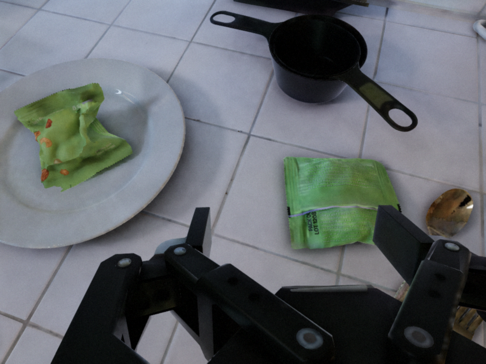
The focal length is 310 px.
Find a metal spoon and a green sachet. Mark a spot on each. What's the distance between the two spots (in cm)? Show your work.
Metal spoon: at (445, 225), depth ≈ 26.5 cm
Green sachet: at (340, 185), depth ≈ 26.1 cm
Gap in the image plane ≈ 10.0 cm
Depth gap = 26.5 - 26.1 = 0.4 cm
Straight-line distance = √(gap in the image plane² + depth gap²) = √(10.0² + 0.4²) = 10.0 cm
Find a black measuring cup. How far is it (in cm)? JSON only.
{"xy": [307, 86], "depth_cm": 29.7}
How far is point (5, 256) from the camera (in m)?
0.261
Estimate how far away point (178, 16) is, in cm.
40.4
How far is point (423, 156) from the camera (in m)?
0.301
